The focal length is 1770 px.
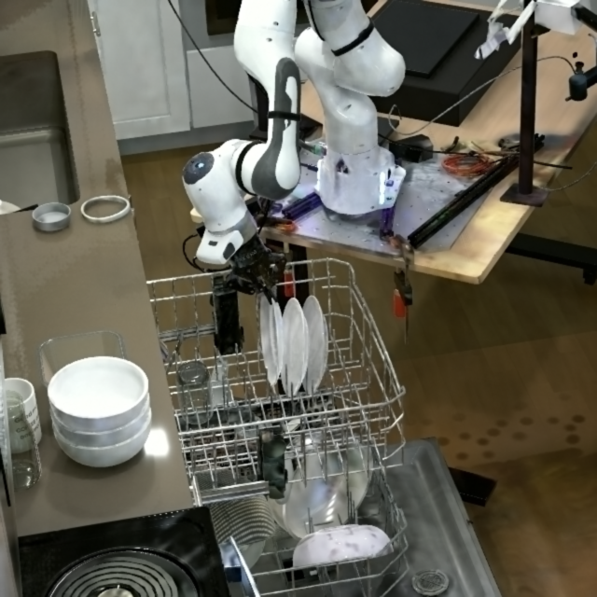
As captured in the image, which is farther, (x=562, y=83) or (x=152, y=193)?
(x=152, y=193)

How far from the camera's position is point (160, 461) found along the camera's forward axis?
2.93 meters

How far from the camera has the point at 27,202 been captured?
405.6 cm

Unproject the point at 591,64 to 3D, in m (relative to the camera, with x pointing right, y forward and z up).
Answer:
(0.731, 4.419, 0.582)

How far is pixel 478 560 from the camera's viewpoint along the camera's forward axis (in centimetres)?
369.1

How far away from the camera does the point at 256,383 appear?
4.60 metres

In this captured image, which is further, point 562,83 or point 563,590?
point 562,83

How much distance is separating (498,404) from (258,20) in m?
1.54

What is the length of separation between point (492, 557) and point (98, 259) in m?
1.21

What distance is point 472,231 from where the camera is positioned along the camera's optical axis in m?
3.81

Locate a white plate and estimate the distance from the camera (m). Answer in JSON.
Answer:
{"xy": [274, 317], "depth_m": 3.541}

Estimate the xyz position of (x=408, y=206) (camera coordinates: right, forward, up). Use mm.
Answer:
(240, 3887, 201)

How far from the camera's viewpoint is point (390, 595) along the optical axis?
3667mm

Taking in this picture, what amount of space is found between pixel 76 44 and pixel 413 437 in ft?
4.13

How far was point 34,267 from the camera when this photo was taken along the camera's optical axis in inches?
135.11

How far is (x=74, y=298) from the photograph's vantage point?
10.953 feet

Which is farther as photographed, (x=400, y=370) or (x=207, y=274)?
(x=400, y=370)

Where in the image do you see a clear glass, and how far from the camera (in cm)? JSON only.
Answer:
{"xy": [196, 391], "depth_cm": 340.8}

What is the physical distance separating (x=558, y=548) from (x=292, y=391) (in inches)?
36.18
